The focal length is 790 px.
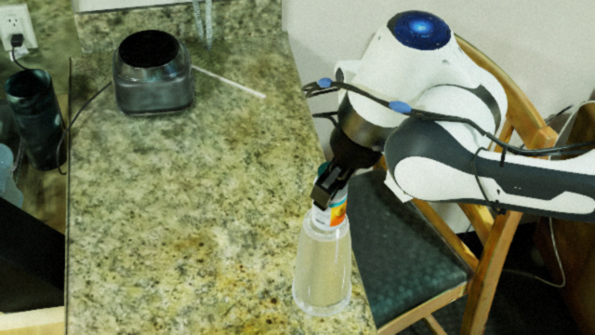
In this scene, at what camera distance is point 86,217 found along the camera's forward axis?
1.45 meters

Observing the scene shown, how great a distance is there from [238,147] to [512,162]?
2.767 feet

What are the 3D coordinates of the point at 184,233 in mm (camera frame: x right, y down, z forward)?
(-204, 118, 1429)

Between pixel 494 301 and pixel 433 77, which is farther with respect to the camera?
pixel 494 301

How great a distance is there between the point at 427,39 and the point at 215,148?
2.588 feet

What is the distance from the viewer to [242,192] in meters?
1.50

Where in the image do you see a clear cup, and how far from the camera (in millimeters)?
[319, 249], 1200 millimeters

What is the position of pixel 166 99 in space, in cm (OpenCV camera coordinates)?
(-26.8, -14.0, 162.3)

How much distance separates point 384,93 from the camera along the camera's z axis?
910mm

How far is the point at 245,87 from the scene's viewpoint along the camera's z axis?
67.28 inches

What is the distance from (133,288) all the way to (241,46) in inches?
27.50

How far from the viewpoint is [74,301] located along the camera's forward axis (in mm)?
1321

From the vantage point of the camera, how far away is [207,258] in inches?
54.73

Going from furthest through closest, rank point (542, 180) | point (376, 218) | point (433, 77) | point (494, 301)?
point (494, 301)
point (376, 218)
point (433, 77)
point (542, 180)

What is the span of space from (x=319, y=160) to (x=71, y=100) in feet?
1.80

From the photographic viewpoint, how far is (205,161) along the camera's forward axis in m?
1.56

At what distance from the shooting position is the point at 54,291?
138.4 centimetres

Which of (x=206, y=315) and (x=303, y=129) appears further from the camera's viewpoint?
(x=303, y=129)
